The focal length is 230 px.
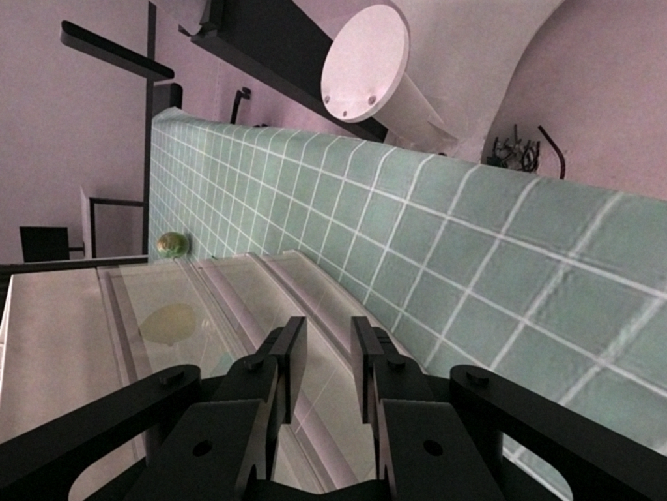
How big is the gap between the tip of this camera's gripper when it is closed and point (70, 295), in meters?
0.154

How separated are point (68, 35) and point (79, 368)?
1701 mm

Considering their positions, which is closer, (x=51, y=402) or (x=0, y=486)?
(x=0, y=486)

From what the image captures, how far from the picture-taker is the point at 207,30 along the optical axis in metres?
0.453

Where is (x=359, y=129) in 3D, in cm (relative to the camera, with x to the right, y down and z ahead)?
(9.5, -44.5, 85.1)

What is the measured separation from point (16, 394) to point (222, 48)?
0.640 metres

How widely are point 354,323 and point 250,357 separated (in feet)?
0.143

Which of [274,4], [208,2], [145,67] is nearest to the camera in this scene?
[208,2]

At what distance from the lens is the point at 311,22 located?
21.37 inches

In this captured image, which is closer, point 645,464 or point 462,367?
point 645,464

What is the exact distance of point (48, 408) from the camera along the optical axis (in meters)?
0.090

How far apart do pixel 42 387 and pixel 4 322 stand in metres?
0.096

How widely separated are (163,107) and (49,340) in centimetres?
178.3

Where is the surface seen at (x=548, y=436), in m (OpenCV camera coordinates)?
(0.037, 0.032, 0.040)

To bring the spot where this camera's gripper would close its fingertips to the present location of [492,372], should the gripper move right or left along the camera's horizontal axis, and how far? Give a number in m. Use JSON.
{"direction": "right", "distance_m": 0.042}

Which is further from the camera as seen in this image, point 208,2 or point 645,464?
point 208,2

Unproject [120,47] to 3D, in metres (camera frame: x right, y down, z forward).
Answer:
(-1.017, -0.967, 1.104)

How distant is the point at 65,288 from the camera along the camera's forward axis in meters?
0.136

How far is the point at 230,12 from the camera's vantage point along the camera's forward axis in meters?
0.435

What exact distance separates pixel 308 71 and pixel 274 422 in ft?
2.396

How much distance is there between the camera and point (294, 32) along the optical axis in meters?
0.528

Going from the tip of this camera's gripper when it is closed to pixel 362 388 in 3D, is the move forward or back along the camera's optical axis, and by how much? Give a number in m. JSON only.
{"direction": "back", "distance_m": 0.029}

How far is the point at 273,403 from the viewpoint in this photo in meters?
0.060

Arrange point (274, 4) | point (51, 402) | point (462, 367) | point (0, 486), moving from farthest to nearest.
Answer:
point (274, 4) > point (51, 402) > point (462, 367) > point (0, 486)

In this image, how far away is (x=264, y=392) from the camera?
0.167 feet

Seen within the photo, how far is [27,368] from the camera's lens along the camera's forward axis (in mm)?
98

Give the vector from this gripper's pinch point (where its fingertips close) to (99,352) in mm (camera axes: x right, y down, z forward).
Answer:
(-112, 10, 13)
